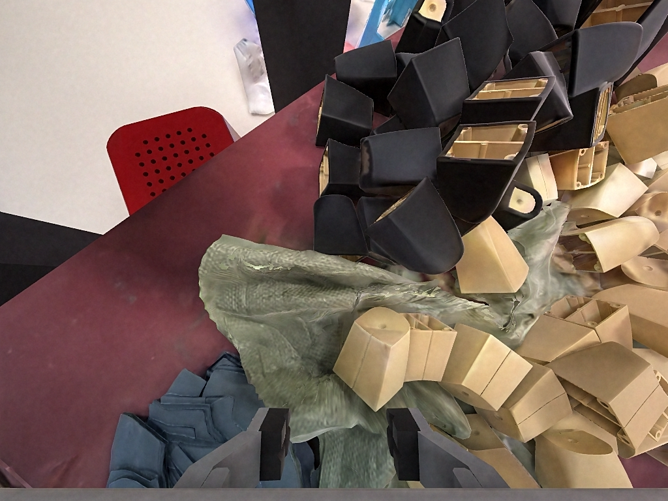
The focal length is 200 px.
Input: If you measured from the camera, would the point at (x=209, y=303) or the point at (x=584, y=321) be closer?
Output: The point at (x=209, y=303)
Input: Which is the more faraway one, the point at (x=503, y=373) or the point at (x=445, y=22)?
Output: The point at (x=445, y=22)
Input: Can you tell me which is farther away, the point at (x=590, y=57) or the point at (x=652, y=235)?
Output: The point at (x=652, y=235)
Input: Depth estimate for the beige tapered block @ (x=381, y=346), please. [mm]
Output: 182 mm
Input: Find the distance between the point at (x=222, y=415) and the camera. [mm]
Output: 197 mm
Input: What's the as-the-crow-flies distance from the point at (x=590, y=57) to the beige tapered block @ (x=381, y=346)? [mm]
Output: 339 mm
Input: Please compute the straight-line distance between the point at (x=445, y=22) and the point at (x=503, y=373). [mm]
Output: 428 mm
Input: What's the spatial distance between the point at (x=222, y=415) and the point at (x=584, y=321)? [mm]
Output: 435 mm
